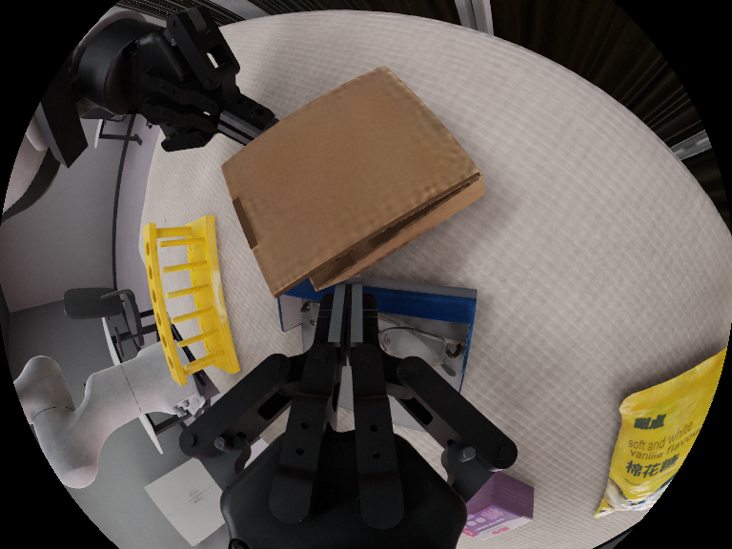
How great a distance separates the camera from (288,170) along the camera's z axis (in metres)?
0.115

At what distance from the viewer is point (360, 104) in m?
0.113

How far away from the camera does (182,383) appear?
0.257 meters

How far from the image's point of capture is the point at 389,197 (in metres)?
0.109

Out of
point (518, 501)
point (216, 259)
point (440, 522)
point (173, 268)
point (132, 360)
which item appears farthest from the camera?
point (132, 360)

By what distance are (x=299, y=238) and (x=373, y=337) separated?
0.055 meters

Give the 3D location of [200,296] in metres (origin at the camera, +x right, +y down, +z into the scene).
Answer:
(-0.234, 0.032, 0.306)

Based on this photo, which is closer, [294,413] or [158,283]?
[294,413]

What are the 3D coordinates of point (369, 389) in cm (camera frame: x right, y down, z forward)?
(0.1, 4.1, 8.5)

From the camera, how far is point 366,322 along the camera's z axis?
0.373 feet

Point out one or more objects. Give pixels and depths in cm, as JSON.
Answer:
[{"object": "eyeglasses", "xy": [412, 338], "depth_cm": 17.0}, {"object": "brown cardboard box", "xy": [314, 160], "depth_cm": 11.4}, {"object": "yellow rack", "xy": [209, 283], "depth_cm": 28.9}]

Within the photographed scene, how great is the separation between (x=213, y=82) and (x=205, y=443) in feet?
0.572

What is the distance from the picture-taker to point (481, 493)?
0.159 meters

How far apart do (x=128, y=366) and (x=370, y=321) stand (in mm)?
513

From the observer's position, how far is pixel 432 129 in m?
0.108

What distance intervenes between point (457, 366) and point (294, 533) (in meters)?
0.161

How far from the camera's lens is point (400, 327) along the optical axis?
168mm

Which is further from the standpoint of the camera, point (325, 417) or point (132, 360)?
point (132, 360)
